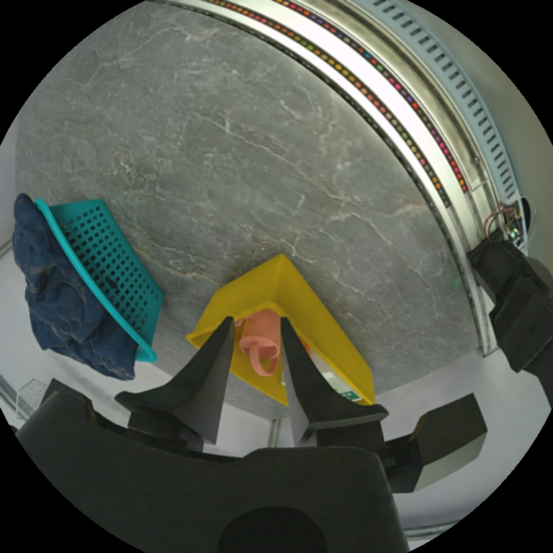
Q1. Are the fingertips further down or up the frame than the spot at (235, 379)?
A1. The fingertips are further up in the frame.

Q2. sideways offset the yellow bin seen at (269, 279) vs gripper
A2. 0.5 cm to the right, approximately.

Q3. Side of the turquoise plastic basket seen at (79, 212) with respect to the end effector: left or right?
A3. Left, judging by the image.

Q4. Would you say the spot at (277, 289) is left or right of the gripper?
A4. Right, I think.

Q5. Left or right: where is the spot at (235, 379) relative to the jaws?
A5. For the spot at (235, 379), it's left.

